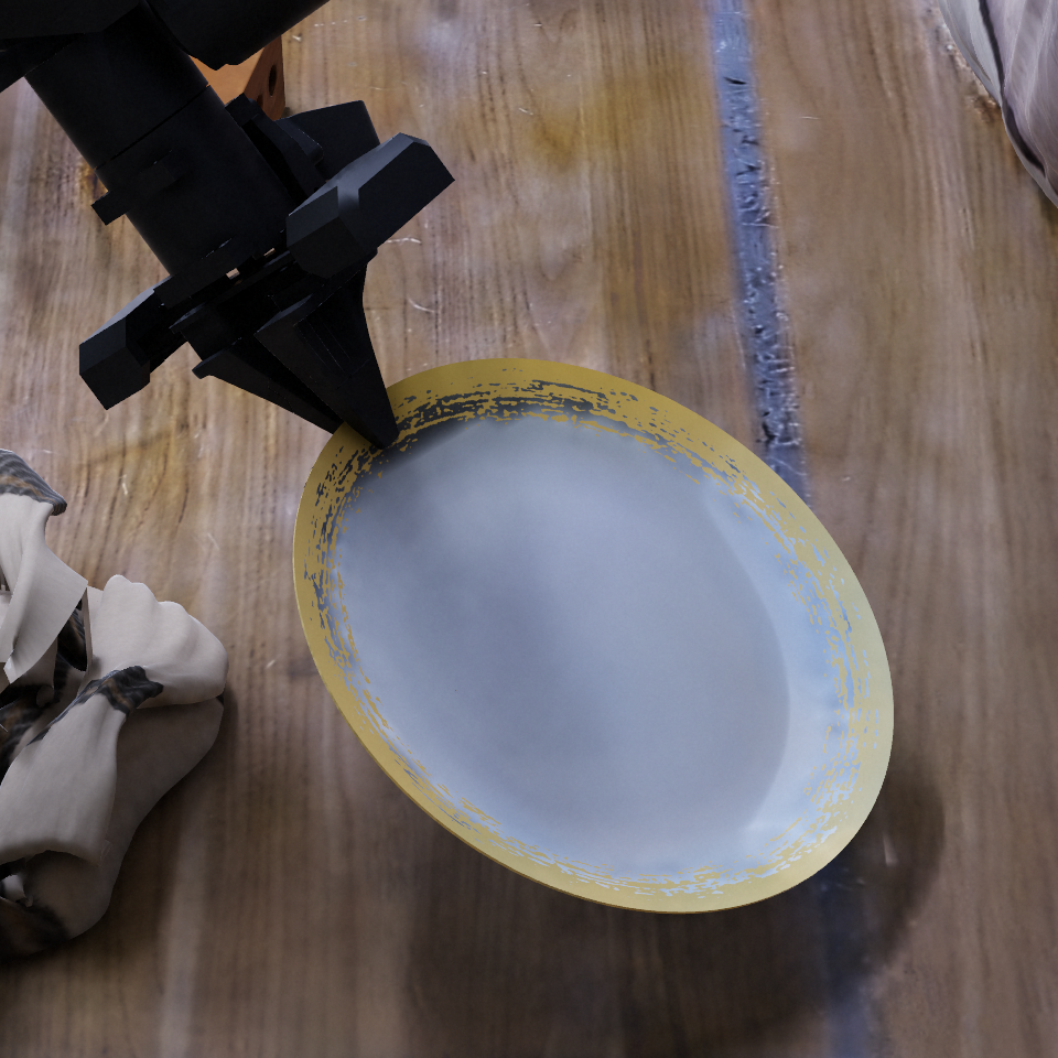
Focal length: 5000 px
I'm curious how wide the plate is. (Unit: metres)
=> 0.26m
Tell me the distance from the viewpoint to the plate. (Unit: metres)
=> 1.98m
